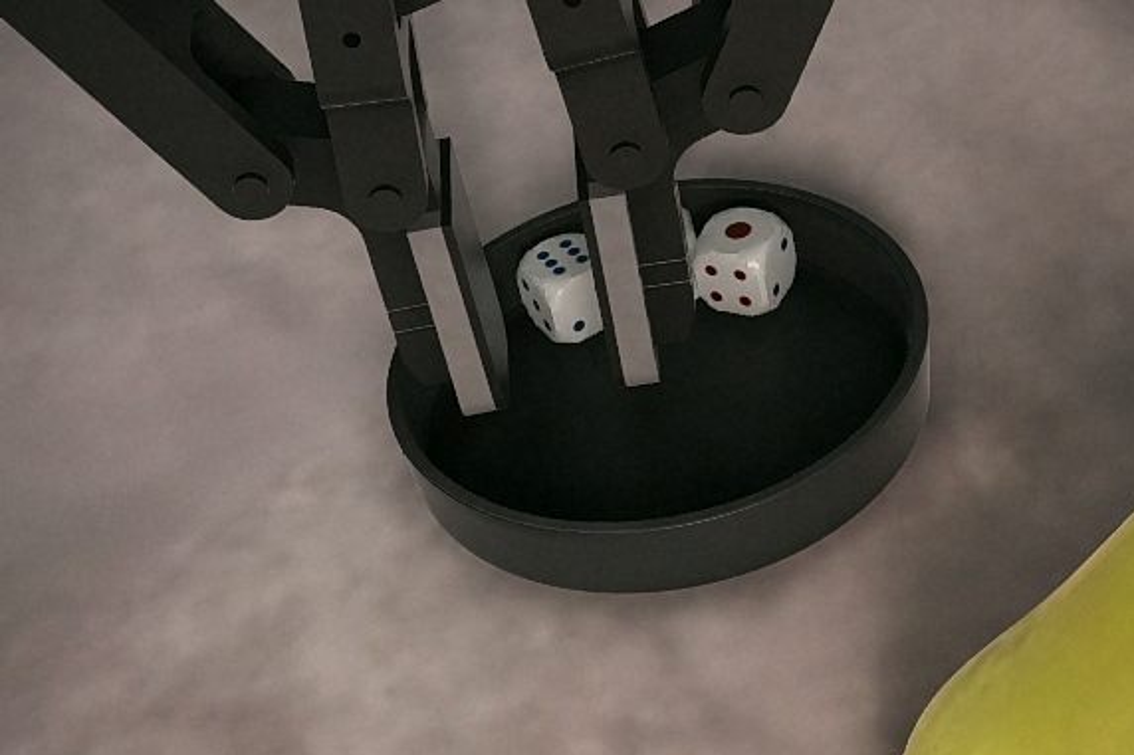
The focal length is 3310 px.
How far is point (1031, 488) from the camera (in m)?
0.483
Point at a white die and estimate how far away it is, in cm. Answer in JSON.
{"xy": [750, 272], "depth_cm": 51.1}
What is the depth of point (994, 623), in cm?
46.3
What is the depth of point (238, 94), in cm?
47.4
